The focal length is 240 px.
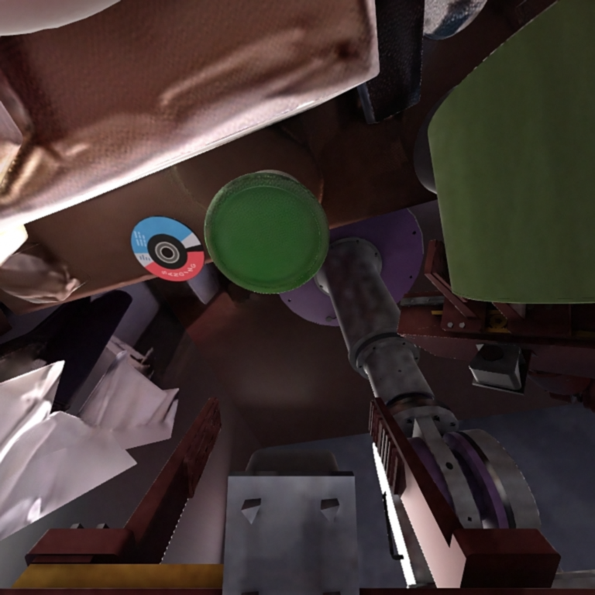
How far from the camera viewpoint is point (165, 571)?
2.52 inches

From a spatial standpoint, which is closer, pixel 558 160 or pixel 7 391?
pixel 558 160

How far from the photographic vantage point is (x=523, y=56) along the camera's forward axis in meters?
0.070

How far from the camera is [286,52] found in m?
0.101

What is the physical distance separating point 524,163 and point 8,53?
20.0cm

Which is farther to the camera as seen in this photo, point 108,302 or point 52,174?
point 108,302

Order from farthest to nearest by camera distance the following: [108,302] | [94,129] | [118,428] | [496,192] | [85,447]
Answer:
[108,302] > [118,428] > [85,447] > [94,129] > [496,192]

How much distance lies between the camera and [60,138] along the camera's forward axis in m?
0.113

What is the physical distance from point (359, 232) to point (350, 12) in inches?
29.11

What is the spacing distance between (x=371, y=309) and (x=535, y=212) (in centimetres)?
49.3

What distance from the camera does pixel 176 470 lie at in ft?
0.325

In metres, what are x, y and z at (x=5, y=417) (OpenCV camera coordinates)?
(-0.385, 0.159, 0.312)

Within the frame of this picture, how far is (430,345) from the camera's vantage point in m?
0.234

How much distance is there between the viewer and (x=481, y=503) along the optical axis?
296 millimetres

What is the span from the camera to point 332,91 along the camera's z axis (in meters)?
0.110

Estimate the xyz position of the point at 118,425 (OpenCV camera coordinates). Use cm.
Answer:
(-39.2, 28.2, 51.9)

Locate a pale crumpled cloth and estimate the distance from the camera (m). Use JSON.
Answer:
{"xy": [113, 407], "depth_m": 0.525}

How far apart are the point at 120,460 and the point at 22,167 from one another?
0.580 m
